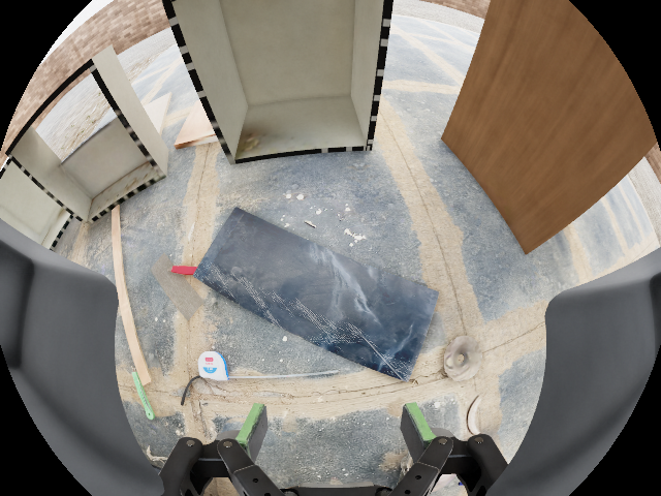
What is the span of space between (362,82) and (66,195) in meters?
1.081

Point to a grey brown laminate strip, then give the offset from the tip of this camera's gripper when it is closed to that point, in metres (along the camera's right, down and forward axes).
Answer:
[183, 303], offset (-0.349, 0.020, 0.338)

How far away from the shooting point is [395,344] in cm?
43.3

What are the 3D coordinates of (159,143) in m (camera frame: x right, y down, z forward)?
(-0.597, -0.366, 0.620)

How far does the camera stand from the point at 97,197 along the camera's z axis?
60.6cm

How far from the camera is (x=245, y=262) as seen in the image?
0.503 metres

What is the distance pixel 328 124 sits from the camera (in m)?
0.681

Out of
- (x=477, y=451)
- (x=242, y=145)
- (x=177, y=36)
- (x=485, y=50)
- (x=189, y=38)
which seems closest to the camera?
(x=477, y=451)

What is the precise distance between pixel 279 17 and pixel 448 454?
2.898 feet

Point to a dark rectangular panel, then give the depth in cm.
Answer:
[269,281], 49.3 cm

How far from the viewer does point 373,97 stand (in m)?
0.485

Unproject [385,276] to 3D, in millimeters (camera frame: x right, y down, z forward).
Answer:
(118, 61, 497)

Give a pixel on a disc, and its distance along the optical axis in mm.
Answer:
(473, 359), 408 mm

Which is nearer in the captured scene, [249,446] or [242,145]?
[249,446]

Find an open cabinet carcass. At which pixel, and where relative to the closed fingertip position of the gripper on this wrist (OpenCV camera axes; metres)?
(90, 173), offset (-0.917, -0.395, 0.400)

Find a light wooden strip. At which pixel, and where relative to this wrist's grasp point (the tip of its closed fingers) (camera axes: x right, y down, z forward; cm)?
(138,358), offset (-47.5, 16.2, 26.9)

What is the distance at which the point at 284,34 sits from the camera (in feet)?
1.666

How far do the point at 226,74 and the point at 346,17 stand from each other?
39.9cm

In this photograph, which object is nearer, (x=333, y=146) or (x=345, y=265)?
(x=345, y=265)

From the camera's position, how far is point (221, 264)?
0.496 metres

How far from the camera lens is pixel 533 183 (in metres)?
0.419

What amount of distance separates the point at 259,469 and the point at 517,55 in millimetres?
723
